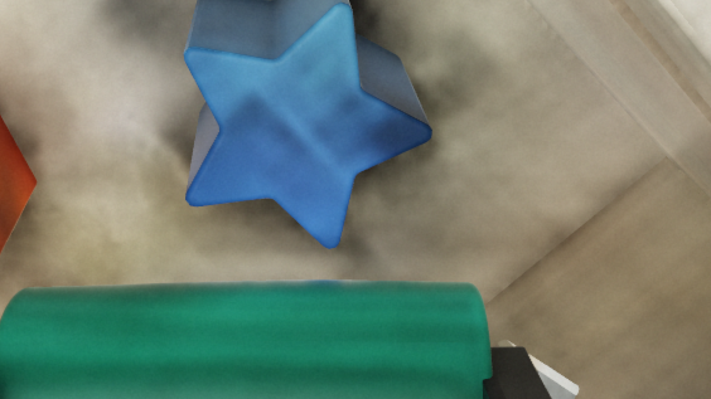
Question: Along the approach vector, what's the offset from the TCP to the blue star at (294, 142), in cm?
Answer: 1.8 centimeters

